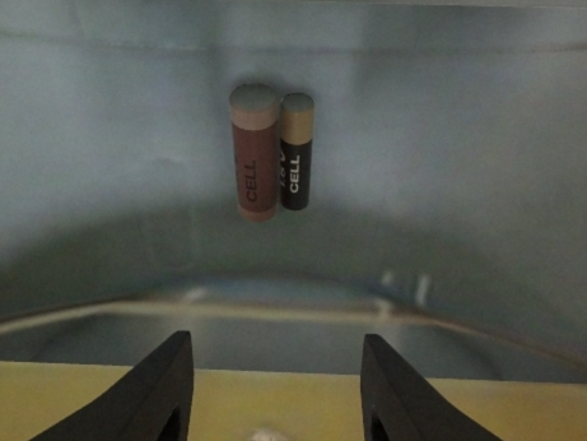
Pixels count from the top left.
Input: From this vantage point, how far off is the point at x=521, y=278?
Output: Around 178 mm.
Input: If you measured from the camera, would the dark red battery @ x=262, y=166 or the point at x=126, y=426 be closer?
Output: The point at x=126, y=426 is closest.
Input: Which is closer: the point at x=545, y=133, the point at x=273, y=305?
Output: The point at x=545, y=133 is nearer the lens.
